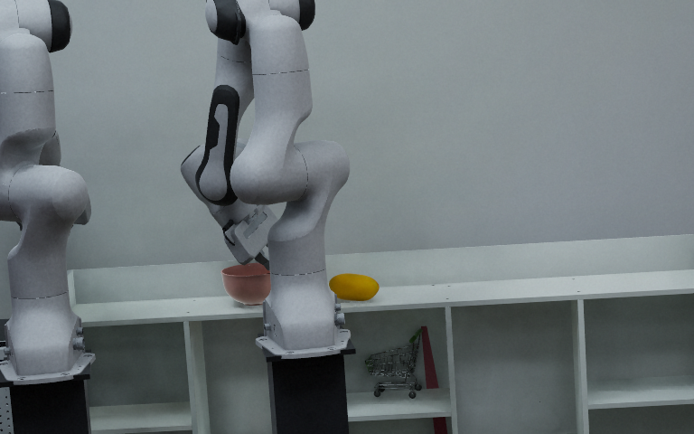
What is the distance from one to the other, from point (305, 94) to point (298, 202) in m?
0.21

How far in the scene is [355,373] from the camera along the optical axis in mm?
3949

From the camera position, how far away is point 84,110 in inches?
155.13

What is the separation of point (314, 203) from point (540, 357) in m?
0.81

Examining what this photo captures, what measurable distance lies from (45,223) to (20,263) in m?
0.10

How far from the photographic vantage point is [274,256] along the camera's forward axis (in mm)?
3388

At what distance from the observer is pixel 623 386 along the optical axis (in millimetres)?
3859

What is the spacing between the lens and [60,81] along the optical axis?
12.900 ft

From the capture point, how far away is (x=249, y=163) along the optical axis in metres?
3.31

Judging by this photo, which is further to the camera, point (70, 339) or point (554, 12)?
point (554, 12)

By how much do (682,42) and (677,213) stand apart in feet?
1.25

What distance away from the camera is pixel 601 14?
385.8cm

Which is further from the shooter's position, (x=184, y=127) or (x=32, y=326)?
(x=184, y=127)

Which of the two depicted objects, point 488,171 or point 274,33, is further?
point 488,171

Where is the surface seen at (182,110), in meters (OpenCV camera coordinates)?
(-0.370, -0.238, 3.931)

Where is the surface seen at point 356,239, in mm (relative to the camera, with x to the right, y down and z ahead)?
(21, 50, 3963)

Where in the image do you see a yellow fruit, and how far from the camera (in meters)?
(352, 286), 3.756 meters

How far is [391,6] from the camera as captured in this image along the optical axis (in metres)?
3.87

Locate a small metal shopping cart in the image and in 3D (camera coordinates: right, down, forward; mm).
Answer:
[417,387], at (157, 382, 3929)
